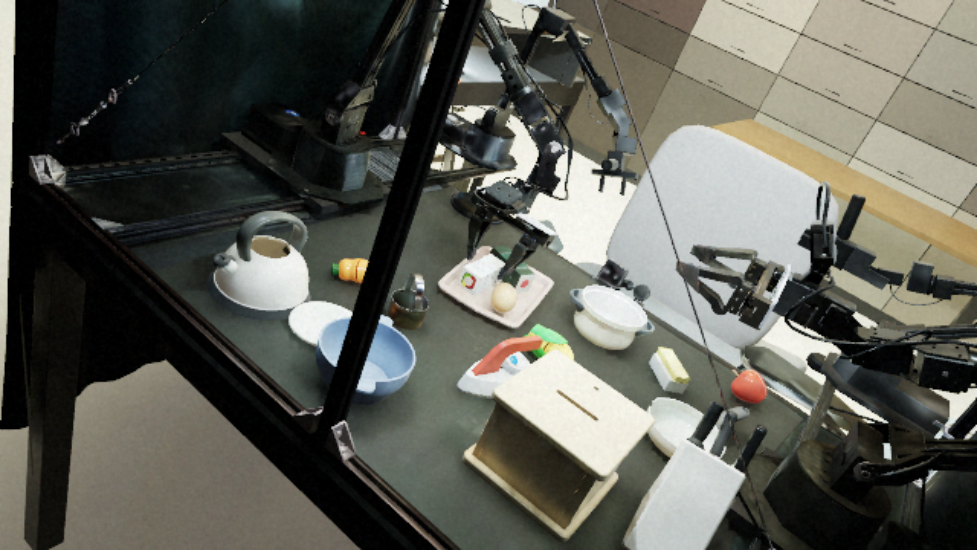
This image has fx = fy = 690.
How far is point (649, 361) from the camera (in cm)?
116.2
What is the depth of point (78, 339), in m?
1.105
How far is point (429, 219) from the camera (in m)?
1.326
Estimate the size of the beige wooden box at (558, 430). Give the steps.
Physical size ≈ 18.1 cm
Edge pixels: (505, 497), (599, 380)
Size in pixels = sqrt((599 - 505)^2 + (497 - 380)^2) = 150 px
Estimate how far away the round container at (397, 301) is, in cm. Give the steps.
Physical size ≈ 8.2 cm
Edge pixels: (401, 328), (419, 273)
Size in pixels = sqrt((419 - 401)^2 + (328 - 273)^2) = 58 px
Distance = focal length * physical size / size in pixels = 690 * 8.2 / 58 = 97.6 cm
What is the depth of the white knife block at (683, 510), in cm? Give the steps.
Physical size ≈ 8.7 cm
Edge pixels: (649, 491), (717, 529)
Size in pixels = sqrt((717 - 649)^2 + (529 - 491)^2) = 78 px
Distance = focal length * physical size / size in pixels = 690 * 8.7 / 78 = 77.0 cm
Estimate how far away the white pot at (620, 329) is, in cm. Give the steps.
Physical size ≈ 12.4 cm
Edge pixels: (579, 288), (631, 341)
Size in pixels = sqrt((631 - 579)^2 + (341 - 288)^2) = 74 px
Distance = focal length * physical size / size in pixels = 690 * 12.4 / 74 = 115.6 cm
